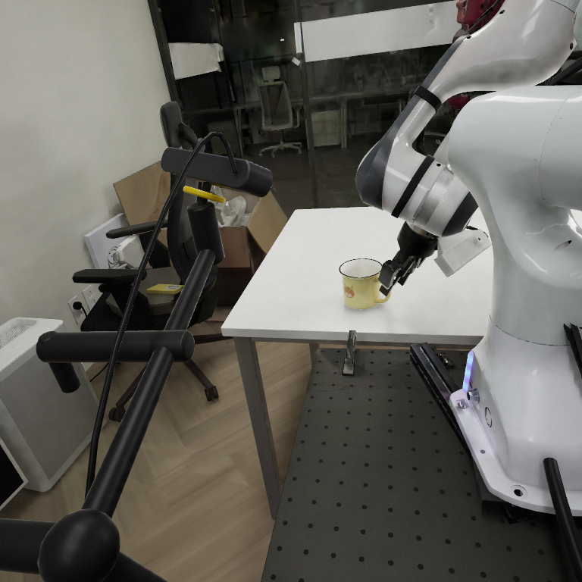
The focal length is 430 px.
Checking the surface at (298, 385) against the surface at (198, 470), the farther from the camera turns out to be the surface at (298, 385).
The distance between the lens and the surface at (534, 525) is 0.46 m.
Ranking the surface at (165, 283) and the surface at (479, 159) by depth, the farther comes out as the surface at (165, 283).
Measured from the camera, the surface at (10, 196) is 1.73 m away.
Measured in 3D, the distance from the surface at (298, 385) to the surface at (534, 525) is 1.42 m.
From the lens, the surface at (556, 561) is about 0.43 m away.
